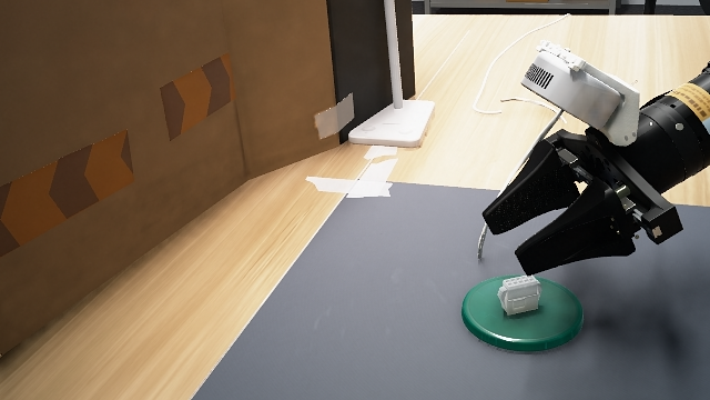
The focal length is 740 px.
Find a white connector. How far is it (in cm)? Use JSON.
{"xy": [523, 287], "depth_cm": 53.1}
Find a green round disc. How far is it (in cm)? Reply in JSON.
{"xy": [537, 332], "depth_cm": 51.9}
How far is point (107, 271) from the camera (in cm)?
63.5
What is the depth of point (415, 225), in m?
0.684
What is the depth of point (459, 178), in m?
0.766
